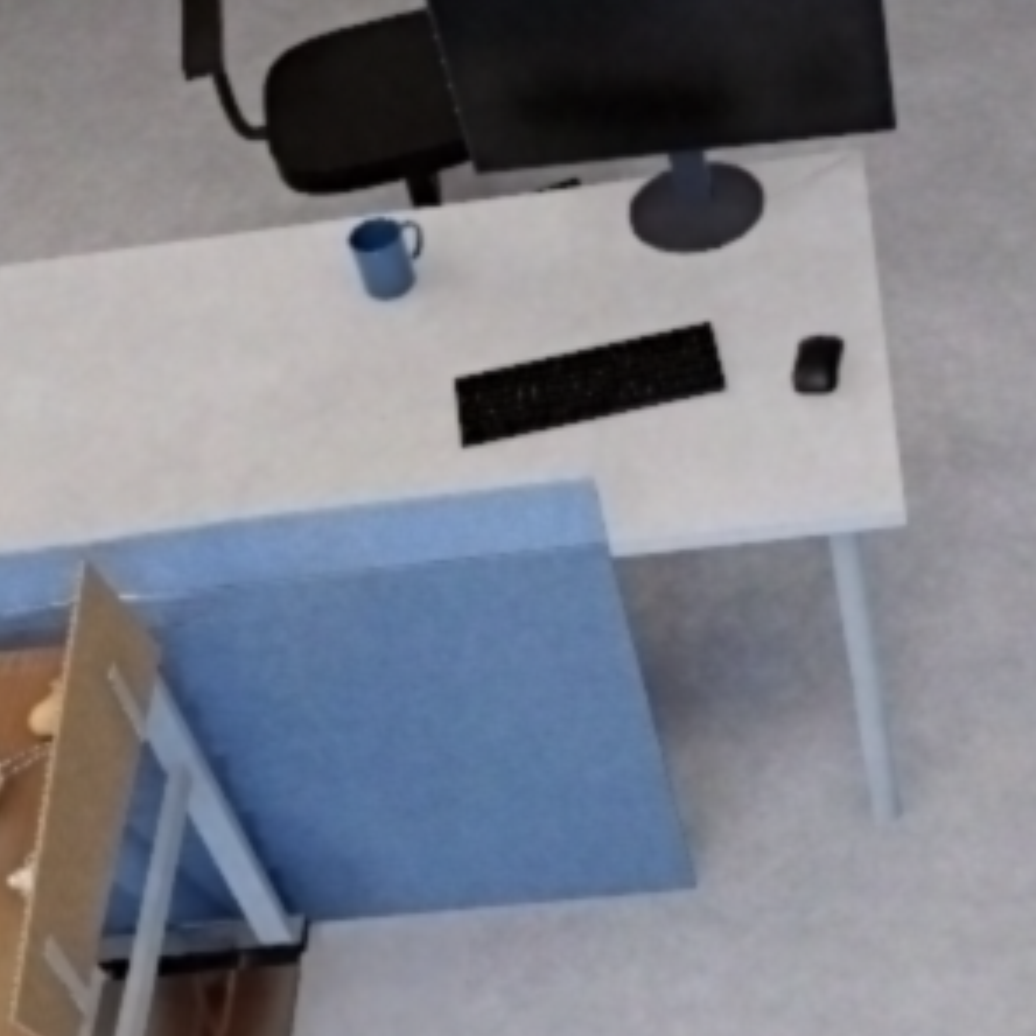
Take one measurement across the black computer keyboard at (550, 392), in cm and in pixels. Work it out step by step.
Physical span ≈ 35.3 cm
Endpoints: (458, 413), (716, 355)
Apparent span = √((716 - 458)² + (413 - 355)²) = 264 px
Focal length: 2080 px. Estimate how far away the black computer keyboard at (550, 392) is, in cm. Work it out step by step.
Distance from the camera = focal length × physical span / apparent span = 2080 × 35.3 / 264 = 278.1 cm
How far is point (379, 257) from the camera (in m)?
2.953
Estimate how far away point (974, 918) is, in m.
2.951
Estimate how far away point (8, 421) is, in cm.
297.6
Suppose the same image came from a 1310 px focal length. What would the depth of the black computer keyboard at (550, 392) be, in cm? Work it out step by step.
Distance from the camera = focal length × physical span / apparent span = 1310 × 35.3 / 264 = 175.2 cm
